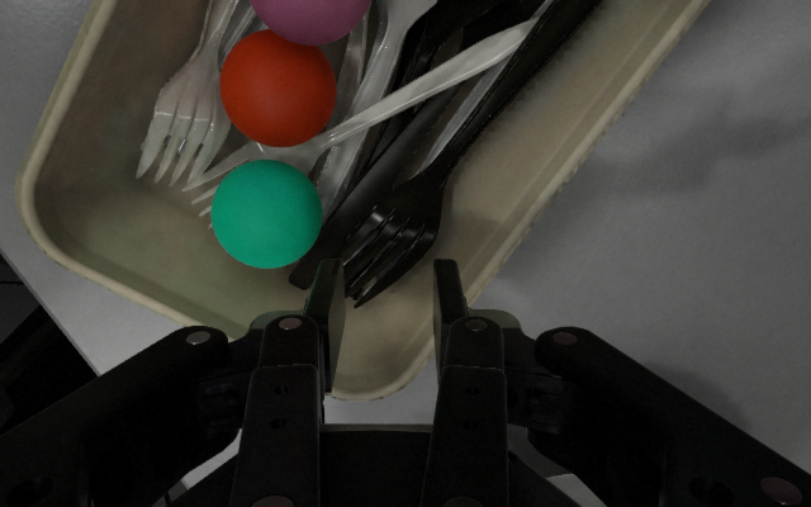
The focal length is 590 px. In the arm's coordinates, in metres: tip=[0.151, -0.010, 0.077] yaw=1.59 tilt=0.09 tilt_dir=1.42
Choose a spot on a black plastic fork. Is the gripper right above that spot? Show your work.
Black plastic fork: pixel (395, 213)
Going straight down, the gripper lands at: (380, 231)
Gap right in the picture ~ 0.006 m
Gap up in the picture ~ 0.007 m
Picture right, in the arm's axes = (cos(yaw), sin(yaw)) = (cos(1.59), sin(1.59)) = (-0.019, 1.000)
Picture up, in the arm's axes = (-sin(yaw), cos(yaw)) = (-1.000, -0.019)
Move = gap right * picture right + gap up * picture up = 0.006 * (-0.019, 1.000) + 0.007 * (-1.000, -0.019) = (-0.007, 0.006) m
Target = tip + move = (0.151, -0.010) + (-0.007, 0.006) = (0.144, -0.004) m
Length of the move = sqrt((-0.007)**2 + 0.006**2) = 0.009 m
Lined up (within 0.02 m)? 0.009 < 0.02, so yes
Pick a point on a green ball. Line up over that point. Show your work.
Green ball: pixel (257, 230)
Going straight down, the gripper lands at: (380, 231)
Gap right in the picture ~ -0.042 m
Gap up in the picture ~ 0.009 m
Picture right, in the arm's axes = (cos(yaw), sin(yaw)) = (cos(1.59), sin(1.59)) = (-0.019, 1.000)
Picture up, in the arm's axes = (-sin(yaw), cos(yaw)) = (-1.000, -0.019)
Move = gap right * picture right + gap up * picture up = -0.042 * (-0.019, 1.000) + 0.009 * (-1.000, -0.019) = (-0.008, -0.042) m
Target = tip + move = (0.151, -0.010) + (-0.008, -0.042) = (0.143, -0.052) m
Length of the move = sqrt((-0.008)**2 + (-0.042)**2) = 0.043 m
Lined up already (within 0.02 m)? 0.043 >= 0.02, so no
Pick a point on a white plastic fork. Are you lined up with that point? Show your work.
White plastic fork: pixel (185, 117)
Going straight down, the gripper lands at: (380, 231)
Gap right in the picture ~ -0.066 m
Gap up in the picture ~ 0.042 m
Picture right, in the arm's axes = (cos(yaw), sin(yaw)) = (cos(1.59), sin(1.59)) = (-0.019, 1.000)
Picture up, in the arm's axes = (-sin(yaw), cos(yaw)) = (-1.000, -0.019)
Move = gap right * picture right + gap up * picture up = -0.066 * (-0.019, 1.000) + 0.042 * (-1.000, -0.019) = (-0.041, -0.067) m
Target = tip + move = (0.151, -0.010) + (-0.041, -0.067) = (0.110, -0.077) m
Length of the move = sqrt((-0.041)**2 + (-0.067)**2) = 0.079 m
Lined up (within 0.02 m)? 0.079 >= 0.02, so no
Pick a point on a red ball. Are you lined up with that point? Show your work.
Red ball: pixel (262, 75)
Going straight down, the gripper lands at: (380, 231)
Gap right in the picture ~ -0.037 m
Gap up in the picture ~ 0.058 m
Picture right, in the arm's axes = (cos(yaw), sin(yaw)) = (cos(1.59), sin(1.59)) = (-0.019, 1.000)
Picture up, in the arm's axes = (-sin(yaw), cos(yaw)) = (-1.000, -0.019)
Move = gap right * picture right + gap up * picture up = -0.037 * (-0.019, 1.000) + 0.058 * (-1.000, -0.019) = (-0.057, -0.038) m
Target = tip + move = (0.151, -0.010) + (-0.057, -0.038) = (0.094, -0.048) m
Length of the move = sqrt((-0.057)**2 + (-0.038)**2) = 0.069 m
Lined up (within 0.02 m)? 0.069 >= 0.02, so no
